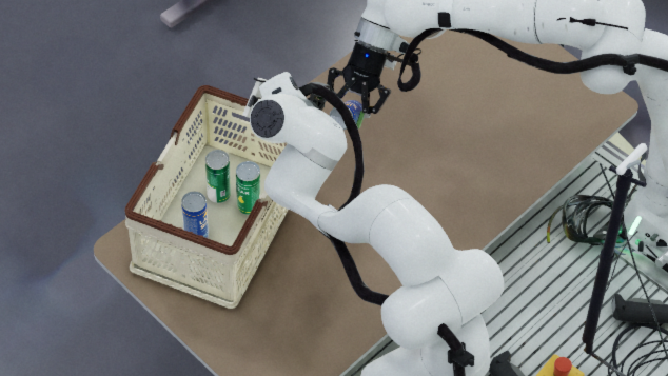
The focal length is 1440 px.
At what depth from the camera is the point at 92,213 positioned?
4.268 meters

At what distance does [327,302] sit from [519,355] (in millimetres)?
450

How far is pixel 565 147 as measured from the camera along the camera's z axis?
10.965 ft

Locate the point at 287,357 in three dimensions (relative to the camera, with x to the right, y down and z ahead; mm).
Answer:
(-97, 352, 2994)

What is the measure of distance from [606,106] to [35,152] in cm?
183.9

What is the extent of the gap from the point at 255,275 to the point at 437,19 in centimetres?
68.6

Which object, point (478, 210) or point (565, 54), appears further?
point (565, 54)

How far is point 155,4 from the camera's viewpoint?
4767 millimetres

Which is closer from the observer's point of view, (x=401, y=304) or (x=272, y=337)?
(x=401, y=304)

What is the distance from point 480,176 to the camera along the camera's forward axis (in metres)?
3.286

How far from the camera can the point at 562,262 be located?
10.883 ft

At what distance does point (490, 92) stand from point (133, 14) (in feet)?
5.577

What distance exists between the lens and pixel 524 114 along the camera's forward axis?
339.7cm

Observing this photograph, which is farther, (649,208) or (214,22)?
(214,22)

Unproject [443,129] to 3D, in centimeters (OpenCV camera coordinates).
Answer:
(25.4, -13.8, 336.3)

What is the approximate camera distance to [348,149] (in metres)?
3.319

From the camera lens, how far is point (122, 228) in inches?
124.79
